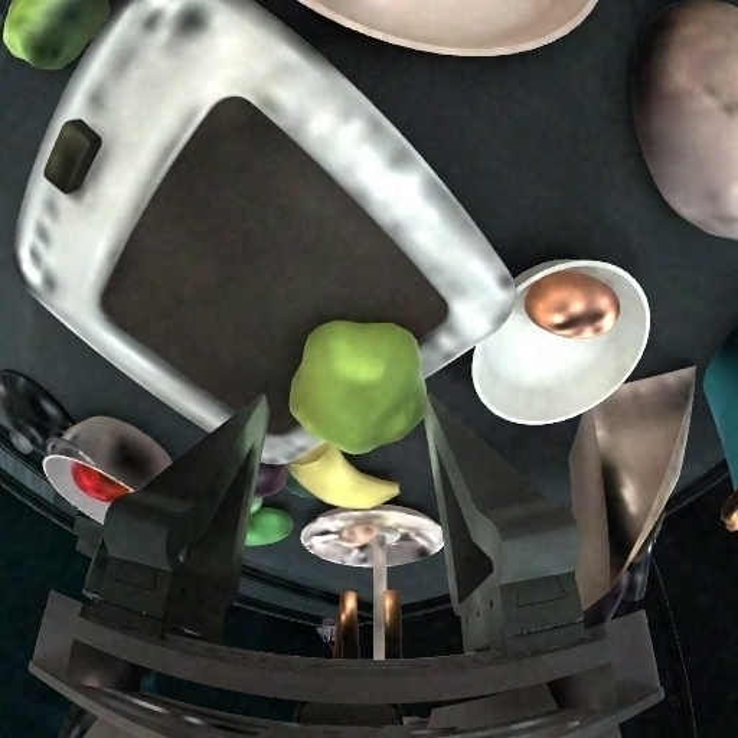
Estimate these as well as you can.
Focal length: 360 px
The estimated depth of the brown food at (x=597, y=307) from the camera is 14.4 centimeters.
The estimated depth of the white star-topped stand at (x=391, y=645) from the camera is 22.2 centimeters.
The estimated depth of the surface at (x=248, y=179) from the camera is 10.0 centimeters.
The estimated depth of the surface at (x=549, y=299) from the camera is 14.6 centimeters.
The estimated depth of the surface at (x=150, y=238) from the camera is 11.0 centimeters.
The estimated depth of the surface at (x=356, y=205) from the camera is 10.6 centimeters.
